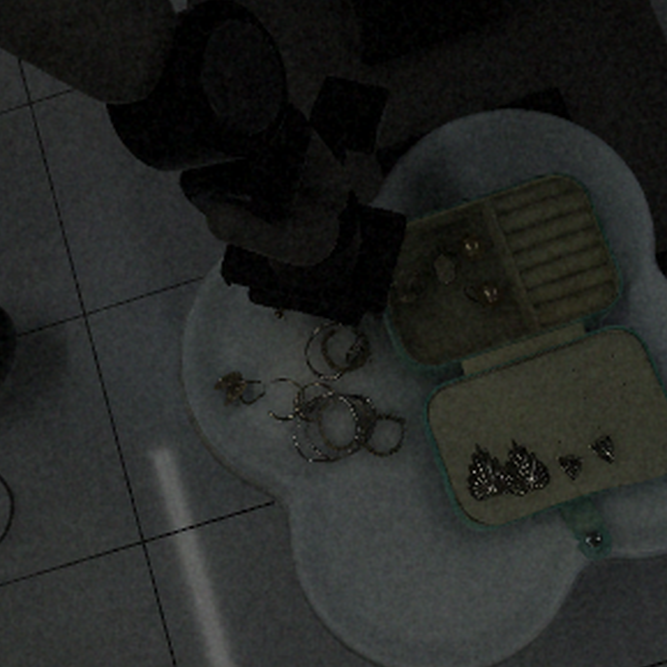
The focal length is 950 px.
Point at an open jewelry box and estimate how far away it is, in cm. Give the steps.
Location: (559, 273)
Edges: (533, 189), (581, 313)
Size in pixels = √((581 − 533)² + (313 − 189)²) = 133 px
True size ≈ 9.4 cm
Depth = focal length × true size / size in pixels = 950 × 9.4 / 133 = 67.1 cm
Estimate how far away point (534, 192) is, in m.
0.661
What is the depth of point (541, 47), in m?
0.995
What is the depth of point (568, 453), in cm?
63.2
